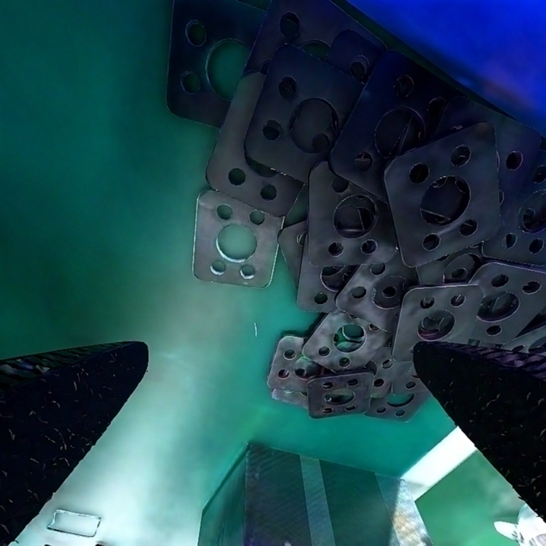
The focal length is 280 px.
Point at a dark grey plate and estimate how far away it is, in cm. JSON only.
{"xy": [359, 394], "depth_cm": 22.1}
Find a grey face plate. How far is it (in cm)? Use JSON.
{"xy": [261, 231], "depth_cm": 16.8}
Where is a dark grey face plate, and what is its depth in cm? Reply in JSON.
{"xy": [308, 348], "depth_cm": 20.0}
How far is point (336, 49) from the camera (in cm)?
12.7
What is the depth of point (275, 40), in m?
0.125
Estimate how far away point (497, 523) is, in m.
0.348
